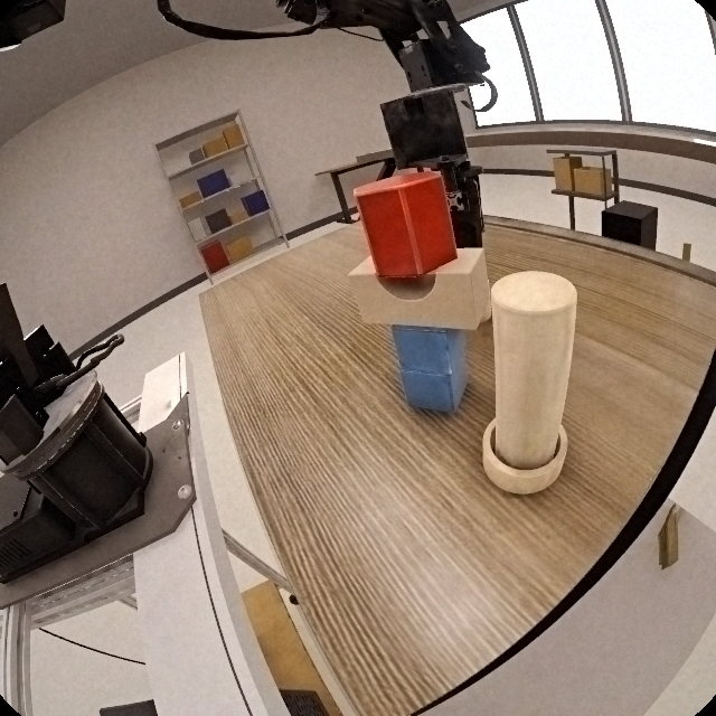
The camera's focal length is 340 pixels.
Could you estimate how far the wooden ring seen at column 518, row 478 is from the camera?
=> 0.126 metres
Which is closest to the camera between the tall wooden cylinder seen at column 524, row 368 and the red faceted block seen at column 405, row 228?
=> the tall wooden cylinder
Give an estimate of the distance between the tall wooden cylinder seen at column 524, row 368 and the wooden arch block seen at column 441, row 305.
=> 0.055 metres
In this picture, how far from the camera is the blue cube seen at column 414, row 352?
=> 0.171 metres
What's the additional depth of pixel column 376, row 158 compared with pixel column 407, row 546?
=> 0.417 metres
Quick one: depth of pixel column 473, row 520?
=> 0.131 metres
What's the distance from my viewpoint to the wooden arch block seen at column 441, row 305?
=> 0.147 metres
